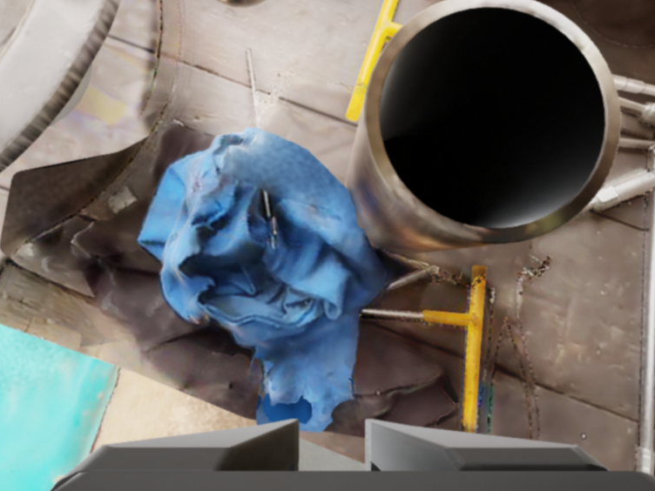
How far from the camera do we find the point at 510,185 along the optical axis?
200mm

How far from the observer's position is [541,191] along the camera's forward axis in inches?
6.46

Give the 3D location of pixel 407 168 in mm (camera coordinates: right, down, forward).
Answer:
(59, -57, 270)

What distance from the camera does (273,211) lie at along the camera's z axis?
0.218 meters

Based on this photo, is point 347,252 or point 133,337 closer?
point 347,252

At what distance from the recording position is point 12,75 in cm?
15.0

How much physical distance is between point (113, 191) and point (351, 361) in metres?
0.214

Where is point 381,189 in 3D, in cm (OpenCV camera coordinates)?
(2.1, -2.2, 14.1)

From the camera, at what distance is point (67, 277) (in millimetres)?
269

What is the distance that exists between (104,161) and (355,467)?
72.1cm

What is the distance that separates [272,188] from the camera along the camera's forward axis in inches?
8.76

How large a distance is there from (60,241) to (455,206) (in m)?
0.293

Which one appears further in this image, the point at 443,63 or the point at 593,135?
the point at 443,63

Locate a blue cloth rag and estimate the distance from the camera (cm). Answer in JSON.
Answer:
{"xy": [208, 205], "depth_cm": 19.9}

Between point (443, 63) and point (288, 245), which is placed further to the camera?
point (288, 245)

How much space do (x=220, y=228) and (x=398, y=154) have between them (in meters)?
0.143

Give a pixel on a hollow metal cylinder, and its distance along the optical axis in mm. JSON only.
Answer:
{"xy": [444, 143], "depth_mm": 266}

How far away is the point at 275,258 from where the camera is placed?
22.5cm

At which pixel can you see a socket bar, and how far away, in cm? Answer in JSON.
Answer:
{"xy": [642, 185], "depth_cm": 26.3}

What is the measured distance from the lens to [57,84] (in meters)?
0.150
